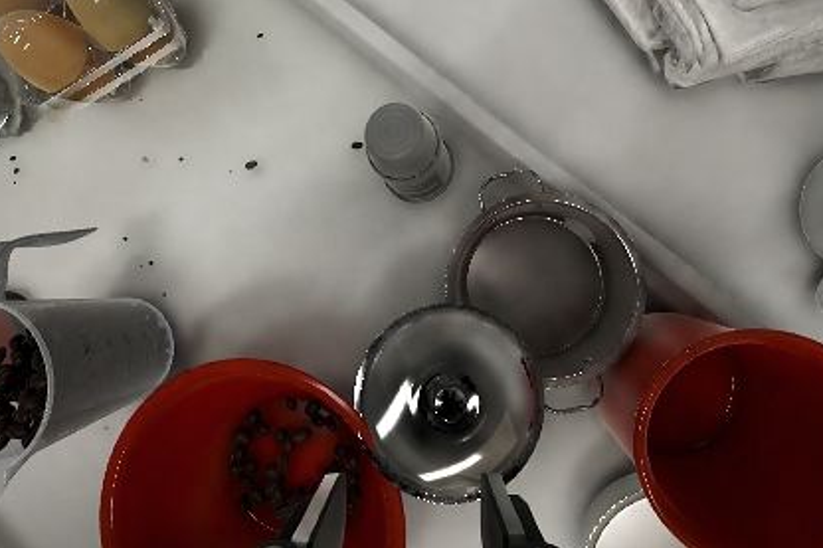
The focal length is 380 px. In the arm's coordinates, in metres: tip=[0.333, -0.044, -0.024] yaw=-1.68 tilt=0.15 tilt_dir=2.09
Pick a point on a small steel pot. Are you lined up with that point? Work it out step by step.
Small steel pot: pixel (606, 303)
Where the gripper would land: (431, 431)
Error right in the image: about 0.095 m
Error up in the image: about 0.056 m
Image right, in the arm's axes = (cos(yaw), sin(yaw)) = (cos(-1.68), sin(-1.68)) = (-0.109, -0.994)
Image up, in the arm's axes = (-sin(yaw), cos(yaw)) = (0.994, -0.109)
Move = error right * image right + error up * image up = 0.095 * (-0.109, -0.994) + 0.056 * (0.994, -0.109) = (0.045, -0.101) m
Goal = tip + move = (0.333, -0.044) + (0.045, -0.101) = (0.378, -0.145) m
Distance to move = sqrt(0.045^2 + (-0.101)^2) = 0.111 m
Lined up (within 0.02 m)? 0.111 >= 0.02, so no
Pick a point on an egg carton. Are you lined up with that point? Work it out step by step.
Egg carton: pixel (28, 30)
Where the gripper would land: (431, 431)
Error right in the image: about -0.213 m
Error up in the image: about 0.200 m
Image right, in the arm's axes = (cos(yaw), sin(yaw)) = (cos(-1.68), sin(-1.68)) = (-0.109, -0.994)
Image up, in the arm's axes = (-sin(yaw), cos(yaw)) = (0.994, -0.109)
Move = error right * image right + error up * image up = -0.213 * (-0.109, -0.994) + 0.200 * (0.994, -0.109) = (0.222, 0.190) m
Goal = tip + move = (0.333, -0.044) + (0.222, 0.190) = (0.555, 0.146) m
Distance to move = sqrt(0.222^2 + 0.190^2) = 0.292 m
Lined up (within 0.02 m)? 0.292 >= 0.02, so no
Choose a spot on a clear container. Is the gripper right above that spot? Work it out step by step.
Clear container: pixel (113, 351)
Where the gripper would land: (431, 431)
Error right in the image: about -0.176 m
Error up in the image: about 0.030 m
Image right, in the arm's axes = (cos(yaw), sin(yaw)) = (cos(-1.68), sin(-1.68)) = (-0.109, -0.994)
Image up, in the arm's axes = (-sin(yaw), cos(yaw)) = (0.994, -0.109)
Move = error right * image right + error up * image up = -0.176 * (-0.109, -0.994) + 0.030 * (0.994, -0.109) = (0.049, 0.172) m
Goal = tip + move = (0.333, -0.044) + (0.049, 0.172) = (0.382, 0.128) m
Distance to move = sqrt(0.049^2 + 0.172^2) = 0.179 m
Lined up (within 0.02 m)? 0.179 >= 0.02, so no
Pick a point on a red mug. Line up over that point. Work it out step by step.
Red mug: pixel (818, 440)
Where the gripper would land: (431, 431)
Error right in the image: about 0.164 m
Error up in the image: about 0.005 m (measured in the arm's xy plane; from this camera angle, the point appears below the landing spot)
Image right, in the arm's axes = (cos(yaw), sin(yaw)) = (cos(-1.68), sin(-1.68)) = (-0.109, -0.994)
Image up, in the arm's axes = (-sin(yaw), cos(yaw)) = (0.994, -0.109)
Move = error right * image right + error up * image up = 0.164 * (-0.109, -0.994) + 0.005 * (0.994, -0.109) = (-0.013, -0.164) m
Goal = tip + move = (0.333, -0.044) + (-0.013, -0.164) = (0.320, -0.208) m
Distance to move = sqrt((-0.013)^2 + (-0.164)^2) = 0.165 m
Already lined up (within 0.02 m)? 0.165 >= 0.02, so no
